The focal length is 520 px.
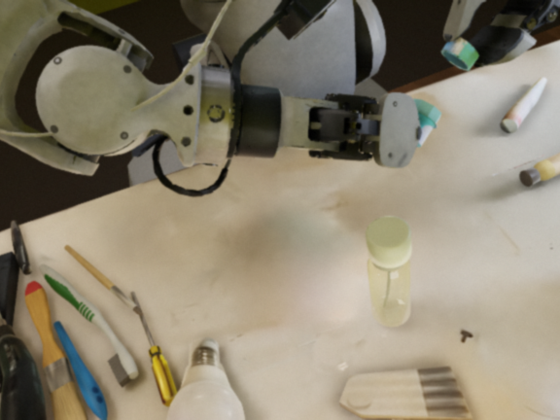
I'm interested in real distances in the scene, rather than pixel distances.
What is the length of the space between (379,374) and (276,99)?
8.59 inches

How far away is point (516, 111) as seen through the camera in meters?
0.55

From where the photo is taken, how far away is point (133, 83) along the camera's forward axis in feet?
1.15

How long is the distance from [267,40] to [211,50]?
133mm

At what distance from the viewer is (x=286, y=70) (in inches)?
26.49

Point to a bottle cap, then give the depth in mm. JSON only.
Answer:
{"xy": [382, 236], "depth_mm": 350}

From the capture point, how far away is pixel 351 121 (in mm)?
385

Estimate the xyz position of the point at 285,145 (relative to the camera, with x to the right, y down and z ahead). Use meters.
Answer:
(0.004, -0.049, 0.393)

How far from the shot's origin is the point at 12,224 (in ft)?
1.89

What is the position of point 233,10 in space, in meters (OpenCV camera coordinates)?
(-0.056, -0.241, 0.631)

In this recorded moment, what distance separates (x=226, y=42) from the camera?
652 mm

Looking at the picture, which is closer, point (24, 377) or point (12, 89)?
point (12, 89)

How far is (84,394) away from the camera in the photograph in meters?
0.41

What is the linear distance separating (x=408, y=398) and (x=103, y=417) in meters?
0.23

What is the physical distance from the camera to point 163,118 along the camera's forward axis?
36.4 centimetres

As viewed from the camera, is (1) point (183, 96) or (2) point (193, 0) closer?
(1) point (183, 96)

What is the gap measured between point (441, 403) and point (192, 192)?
0.25 metres

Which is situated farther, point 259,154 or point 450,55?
point 450,55
